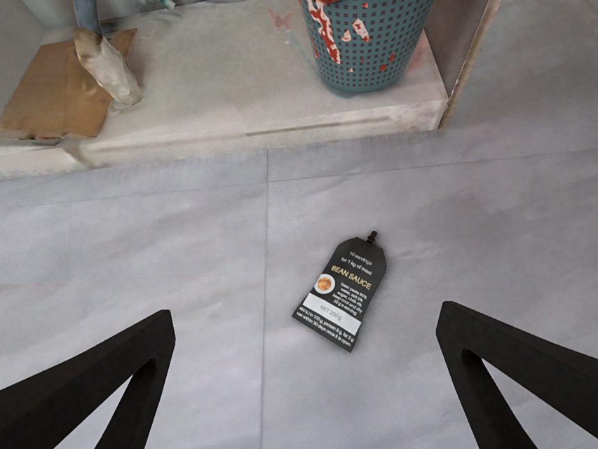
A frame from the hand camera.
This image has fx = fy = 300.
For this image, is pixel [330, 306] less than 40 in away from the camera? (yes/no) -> yes
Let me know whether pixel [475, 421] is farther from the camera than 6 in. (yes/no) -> no
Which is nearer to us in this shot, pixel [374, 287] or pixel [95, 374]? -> pixel [95, 374]
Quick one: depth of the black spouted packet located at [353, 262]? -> 21.3 in
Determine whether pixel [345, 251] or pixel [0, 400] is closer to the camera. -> pixel [0, 400]
